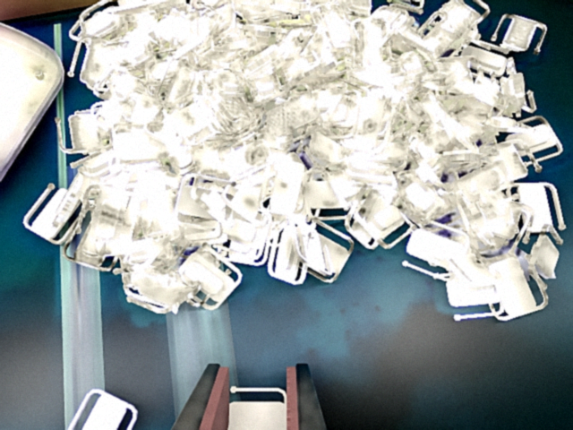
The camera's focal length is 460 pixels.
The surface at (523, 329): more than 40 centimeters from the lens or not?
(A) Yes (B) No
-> (B)
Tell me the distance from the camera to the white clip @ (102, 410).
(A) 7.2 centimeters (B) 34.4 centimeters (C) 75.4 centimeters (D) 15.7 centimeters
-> (D)
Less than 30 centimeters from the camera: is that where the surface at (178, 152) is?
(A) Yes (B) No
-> (A)
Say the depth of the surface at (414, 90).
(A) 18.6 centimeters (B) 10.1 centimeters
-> (A)
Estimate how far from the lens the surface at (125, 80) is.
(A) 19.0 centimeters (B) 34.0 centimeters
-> (A)
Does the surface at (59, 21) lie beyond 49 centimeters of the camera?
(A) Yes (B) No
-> (B)
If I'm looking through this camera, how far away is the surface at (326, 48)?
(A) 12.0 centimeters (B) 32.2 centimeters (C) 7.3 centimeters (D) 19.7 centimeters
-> (D)
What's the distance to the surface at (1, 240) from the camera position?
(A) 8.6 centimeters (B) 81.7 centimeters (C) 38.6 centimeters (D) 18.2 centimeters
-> (D)
